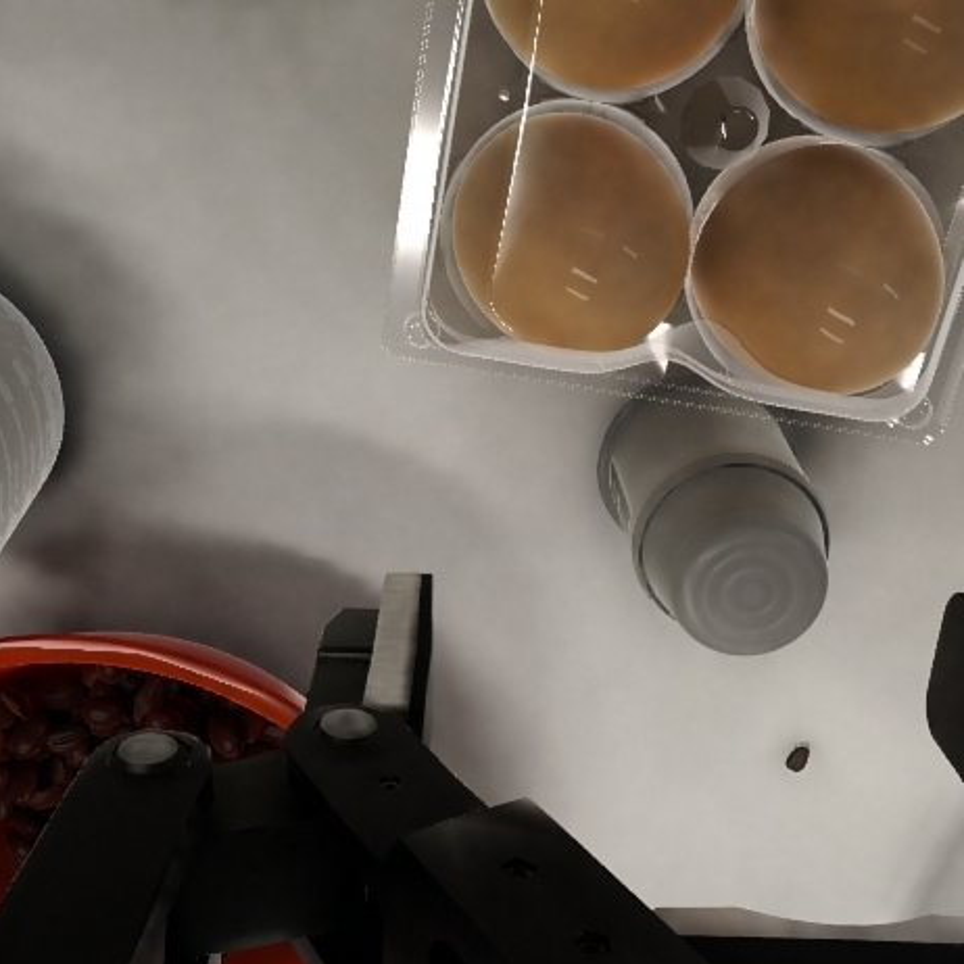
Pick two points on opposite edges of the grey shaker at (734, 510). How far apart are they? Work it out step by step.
Actual size: about 3.7 cm
Edge pixels: (632, 555), (807, 479)
Apparent size = sqrt((807 - 632)^2 + (555 - 479)^2) = 191 px
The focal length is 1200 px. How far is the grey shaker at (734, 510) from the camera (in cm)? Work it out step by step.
Distance from the camera = focal length * actual size / apparent size = 1200 * 3.7 / 191 = 23.2 cm
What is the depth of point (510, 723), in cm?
31.6
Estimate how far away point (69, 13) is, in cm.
25.4
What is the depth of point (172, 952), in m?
0.114
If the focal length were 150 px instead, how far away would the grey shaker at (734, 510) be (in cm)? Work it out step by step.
Distance from the camera = focal length * actual size / apparent size = 150 * 3.7 / 191 = 2.9 cm
